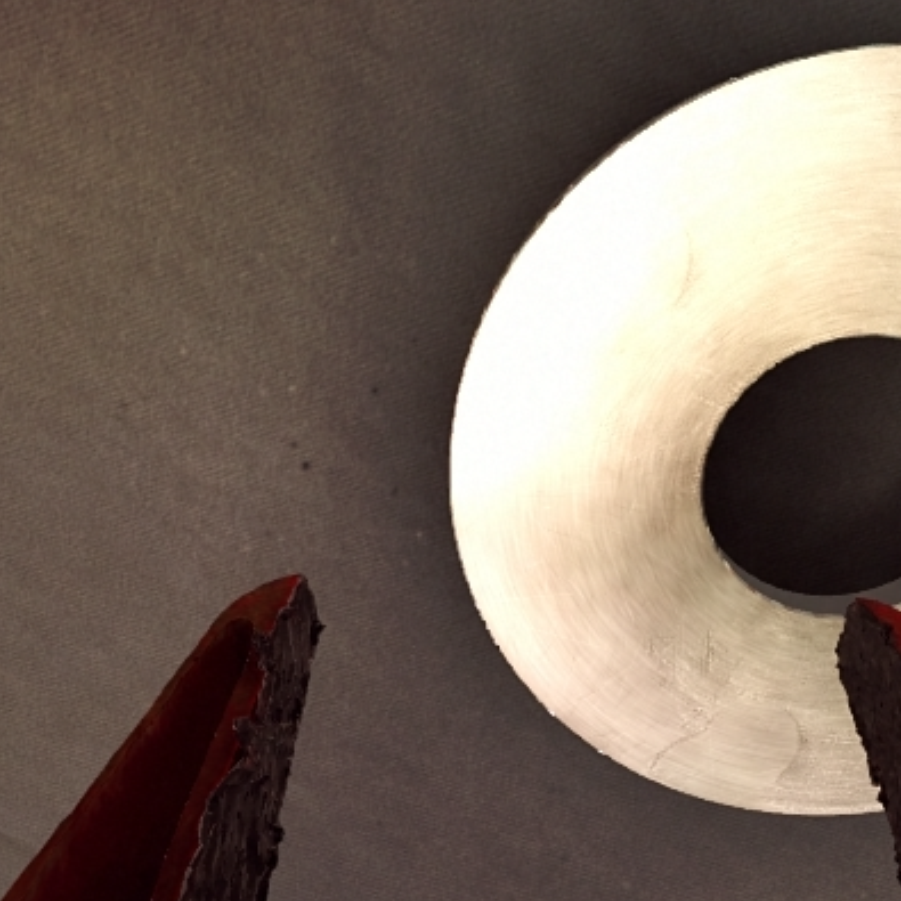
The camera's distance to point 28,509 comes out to 196 millimeters.
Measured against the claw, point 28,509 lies left.
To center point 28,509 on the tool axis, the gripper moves 116 millimeters left and 35 millimeters down.
